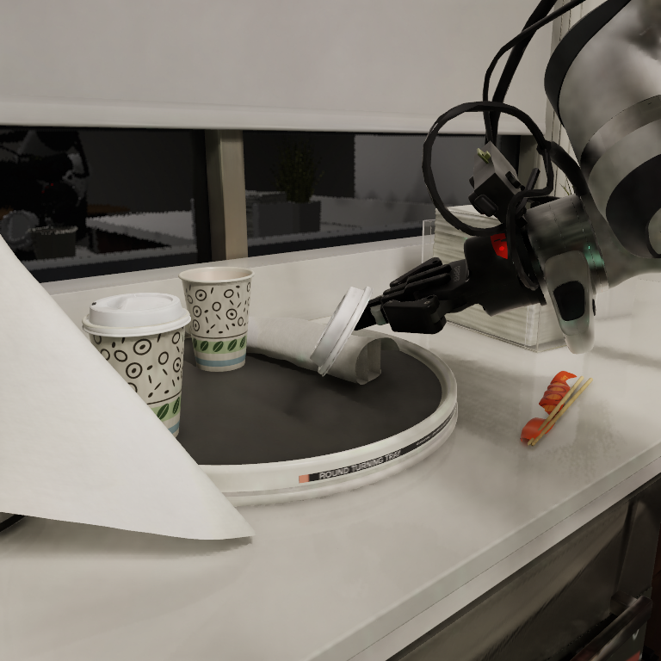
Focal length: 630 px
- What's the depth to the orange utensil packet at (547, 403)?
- 0.70m
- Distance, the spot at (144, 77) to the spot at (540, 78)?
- 0.97m
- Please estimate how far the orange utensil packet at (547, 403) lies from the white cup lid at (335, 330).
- 0.30m
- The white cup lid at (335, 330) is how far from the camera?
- 0.54m
